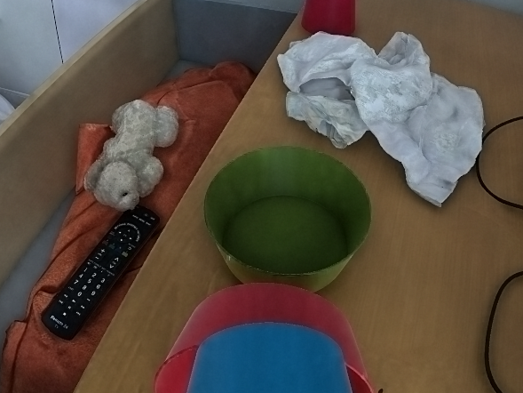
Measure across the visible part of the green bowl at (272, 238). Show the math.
Physical size ~ 12.1 cm
Edge pixels: (203, 206), (369, 227)
Apparent size = sqrt((369 - 203)**2 + (227 - 206)**2) = 167 px
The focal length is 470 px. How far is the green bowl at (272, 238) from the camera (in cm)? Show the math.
Depth = focal length * physical size / apparent size = 470 * 12.1 / 167 = 34.1 cm
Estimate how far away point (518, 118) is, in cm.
45.1
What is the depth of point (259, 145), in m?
0.442
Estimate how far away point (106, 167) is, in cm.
59.6
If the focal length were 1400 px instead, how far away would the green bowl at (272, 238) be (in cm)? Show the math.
Depth = focal length * physical size / apparent size = 1400 * 12.1 / 167 = 101.4 cm
